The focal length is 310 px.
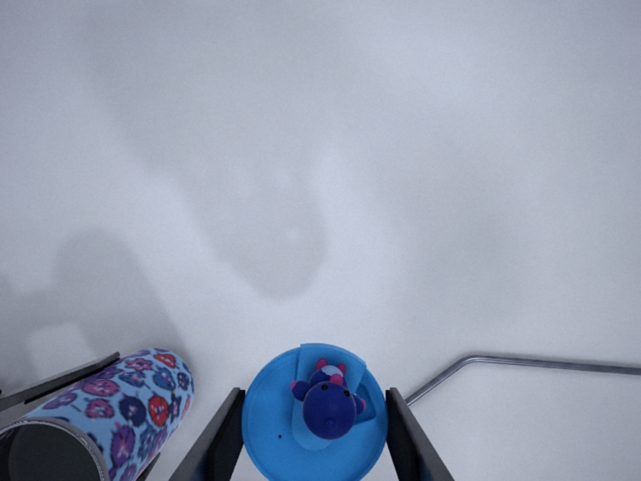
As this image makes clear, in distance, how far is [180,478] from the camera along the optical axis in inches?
4.24

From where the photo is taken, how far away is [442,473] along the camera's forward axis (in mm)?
110

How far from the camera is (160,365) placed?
0.246 metres

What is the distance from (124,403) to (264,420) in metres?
0.098

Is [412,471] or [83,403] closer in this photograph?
[412,471]

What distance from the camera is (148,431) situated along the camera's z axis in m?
0.202

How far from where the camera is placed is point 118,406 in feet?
0.630

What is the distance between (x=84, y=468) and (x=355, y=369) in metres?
0.212

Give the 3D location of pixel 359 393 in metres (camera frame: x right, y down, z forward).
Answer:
(0.021, 0.083, 0.169)

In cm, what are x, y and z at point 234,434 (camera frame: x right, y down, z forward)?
(-4.2, 9.4, 15.1)

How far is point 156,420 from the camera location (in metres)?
0.211

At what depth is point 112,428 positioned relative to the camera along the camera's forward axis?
0.585ft

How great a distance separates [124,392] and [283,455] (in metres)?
0.116

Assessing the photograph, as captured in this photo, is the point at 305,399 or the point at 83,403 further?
the point at 83,403

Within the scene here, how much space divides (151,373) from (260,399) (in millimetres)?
116

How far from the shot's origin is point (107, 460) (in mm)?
167

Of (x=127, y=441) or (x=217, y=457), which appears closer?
(x=217, y=457)
